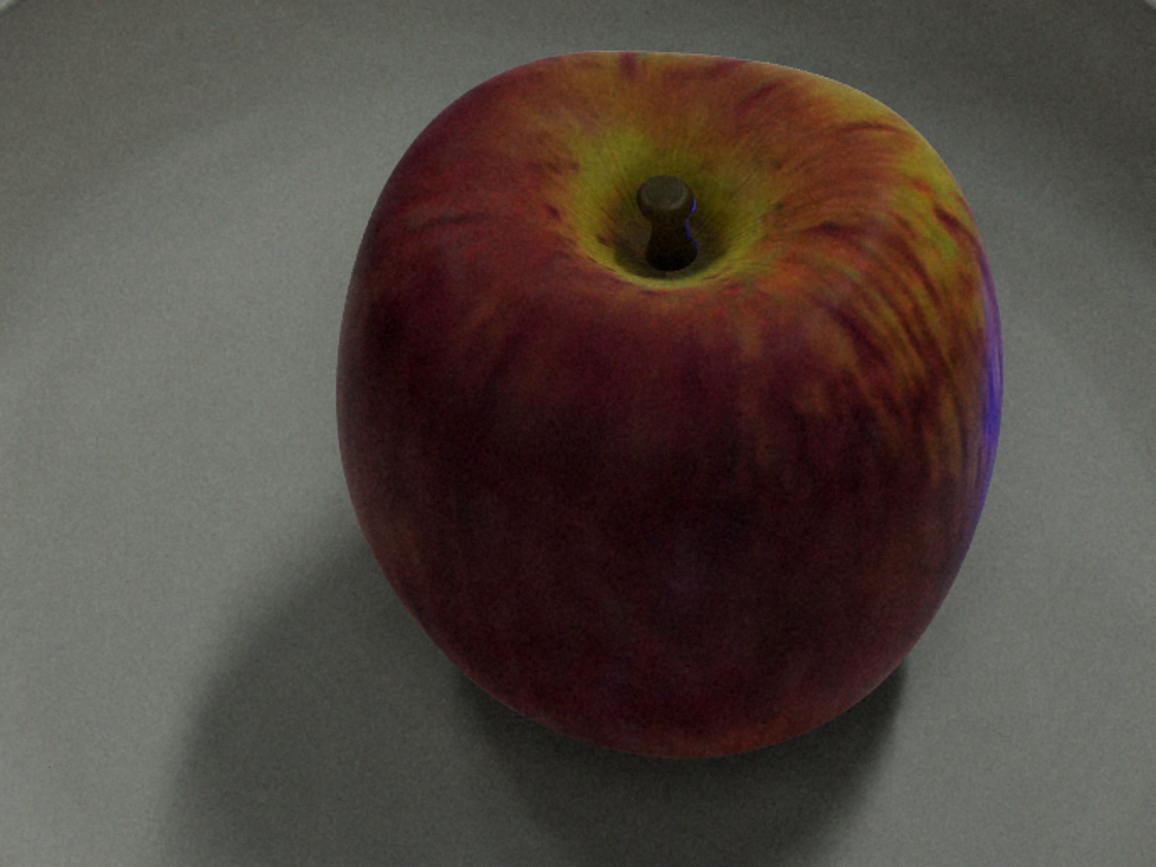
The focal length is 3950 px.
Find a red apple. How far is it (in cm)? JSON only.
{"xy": [751, 509], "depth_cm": 39.0}
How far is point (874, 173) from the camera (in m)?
0.40
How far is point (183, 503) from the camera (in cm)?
45.8
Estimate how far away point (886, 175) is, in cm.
40.3
